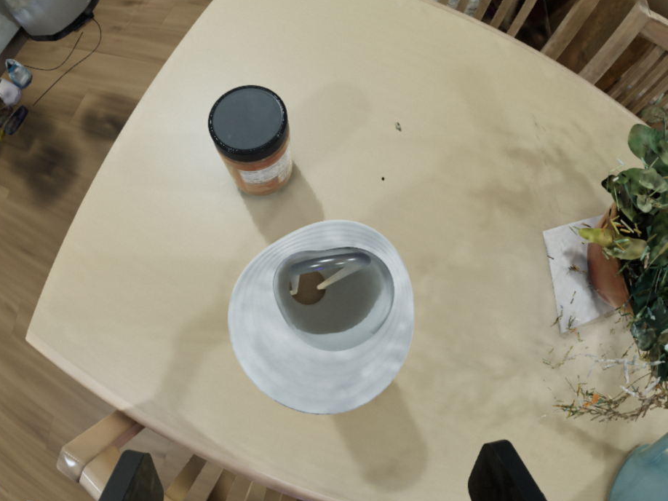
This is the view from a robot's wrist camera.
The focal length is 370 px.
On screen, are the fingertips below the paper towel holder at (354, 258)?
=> yes
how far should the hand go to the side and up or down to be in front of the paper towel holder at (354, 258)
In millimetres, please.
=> right: 16; up: 39
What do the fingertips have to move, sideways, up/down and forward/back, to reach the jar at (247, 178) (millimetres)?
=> left: 56; up: 43; forward: 298
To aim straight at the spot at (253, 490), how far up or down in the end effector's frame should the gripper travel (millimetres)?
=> down: 360
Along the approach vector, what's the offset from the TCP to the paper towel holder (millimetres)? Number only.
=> 55
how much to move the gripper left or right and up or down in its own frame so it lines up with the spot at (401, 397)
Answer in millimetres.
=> right: 115; down: 200
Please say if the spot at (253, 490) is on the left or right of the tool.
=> left
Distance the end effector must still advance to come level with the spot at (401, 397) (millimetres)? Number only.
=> 250
